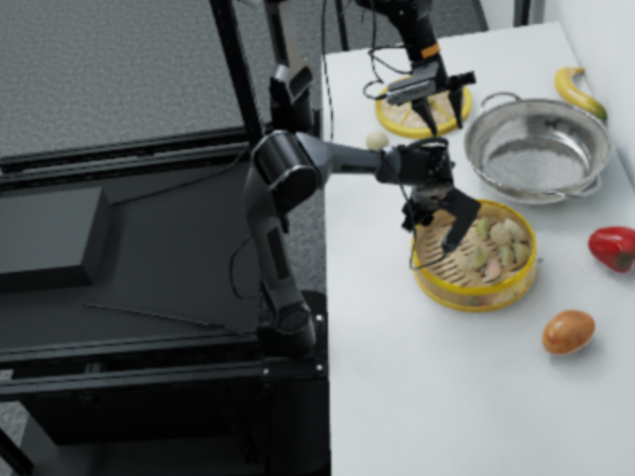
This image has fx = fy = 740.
Input: Could you figure out which of the silver pot located at (x=568, y=148) and the brown potato located at (x=568, y=336) is farther away?
Output: Comparing the silver pot located at (x=568, y=148) with the brown potato located at (x=568, y=336), the object at greater depth is the silver pot.
Input: Length of the straight line joining the red bell pepper located at (x=614, y=251) and the silver pot located at (x=568, y=148), in feet?
Output: The straight-line distance between the red bell pepper located at (x=614, y=251) and the silver pot located at (x=568, y=148) is 1.1 ft.
Input: Estimate how far from the lens the red bell pepper located at (x=614, y=251) is. In feet, please.
Output: Along the camera's viewing axis, the red bell pepper located at (x=614, y=251) is 4.3 ft out.
Input: dist the bamboo steamer located at (x=463, y=296) to the point at (x=44, y=404), in feet?
Output: A straight line from the bamboo steamer located at (x=463, y=296) to the point at (x=44, y=404) would be 3.3 ft long.
Input: The bamboo steamer located at (x=463, y=296) and the point at (x=375, y=110): which is further from the camera?
Output: Of the bamboo steamer located at (x=463, y=296) and the point at (x=375, y=110), the one sitting further away is the point at (x=375, y=110).
